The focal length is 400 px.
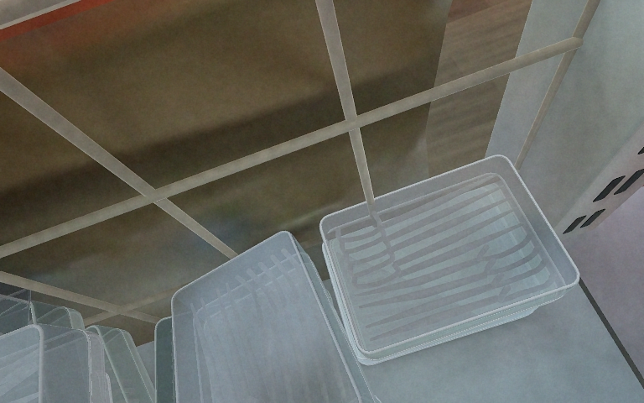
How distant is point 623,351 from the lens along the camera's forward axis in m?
0.165

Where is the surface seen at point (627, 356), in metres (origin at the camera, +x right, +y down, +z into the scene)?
(0.125, 0.063, 0.164)

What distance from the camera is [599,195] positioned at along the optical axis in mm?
141

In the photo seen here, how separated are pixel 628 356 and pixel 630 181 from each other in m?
0.077

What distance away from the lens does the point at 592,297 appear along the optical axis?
0.176m

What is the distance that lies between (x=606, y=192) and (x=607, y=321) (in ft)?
0.215

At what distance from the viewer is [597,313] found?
6.81 inches

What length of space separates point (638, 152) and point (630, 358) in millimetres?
97

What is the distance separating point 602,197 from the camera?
0.145 m

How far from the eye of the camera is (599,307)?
6.84 inches

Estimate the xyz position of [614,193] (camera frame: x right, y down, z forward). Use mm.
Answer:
(106, -3, 145)

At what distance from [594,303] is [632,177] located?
6.7 centimetres

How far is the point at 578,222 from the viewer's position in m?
0.167

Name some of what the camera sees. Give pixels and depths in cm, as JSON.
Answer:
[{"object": "floss pick box", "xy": [458, 261], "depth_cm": 14.4}]

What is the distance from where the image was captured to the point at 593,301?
175 mm
